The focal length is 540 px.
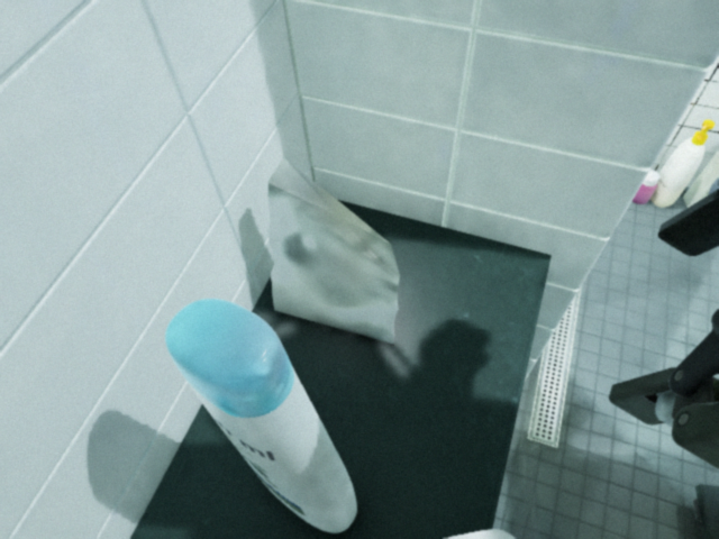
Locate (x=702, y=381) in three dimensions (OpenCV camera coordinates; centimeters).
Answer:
(11.2, 3.7, 17.6)

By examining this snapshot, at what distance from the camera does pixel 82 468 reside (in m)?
0.27

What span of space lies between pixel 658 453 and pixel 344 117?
1.21 metres

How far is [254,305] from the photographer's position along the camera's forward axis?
1.386 ft

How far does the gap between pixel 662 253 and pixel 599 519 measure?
767 mm

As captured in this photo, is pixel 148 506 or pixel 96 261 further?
pixel 148 506

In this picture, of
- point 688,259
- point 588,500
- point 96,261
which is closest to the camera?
point 96,261

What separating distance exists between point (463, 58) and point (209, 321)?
0.23m

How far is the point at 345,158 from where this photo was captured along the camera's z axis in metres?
0.43

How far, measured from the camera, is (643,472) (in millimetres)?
1207

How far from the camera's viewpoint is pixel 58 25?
0.614ft

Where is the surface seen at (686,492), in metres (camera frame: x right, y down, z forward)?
(0.718, 0.489, 1.181)

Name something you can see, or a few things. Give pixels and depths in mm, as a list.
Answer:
- white shampoo bottle (298, 477): 222 mm
- lotion bottle (670, 179): 1522 mm

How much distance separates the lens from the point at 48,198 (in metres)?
0.20

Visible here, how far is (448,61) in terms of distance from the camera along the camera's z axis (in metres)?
0.33

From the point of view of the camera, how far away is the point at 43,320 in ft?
0.72

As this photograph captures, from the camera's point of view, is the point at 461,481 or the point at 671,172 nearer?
the point at 461,481

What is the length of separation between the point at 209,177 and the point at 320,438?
16.7cm
